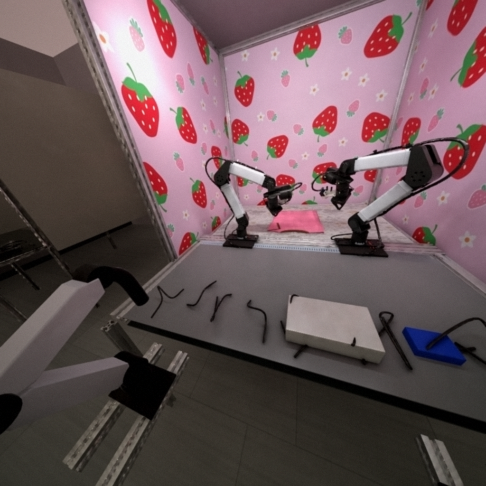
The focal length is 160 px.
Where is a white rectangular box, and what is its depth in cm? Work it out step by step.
Location: (306, 313)
Opposite edges: (330, 351), (342, 303)
Apparent span = sqrt((342 - 330)^2 + (351 - 303)^2) = 49 px
True span: about 13.3 cm
Distance from the camera = focal length * true span / apparent span = 160 * 13.3 / 49 = 43.4 cm
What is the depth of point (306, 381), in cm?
94.0
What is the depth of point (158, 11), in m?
0.693
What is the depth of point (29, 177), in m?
1.176
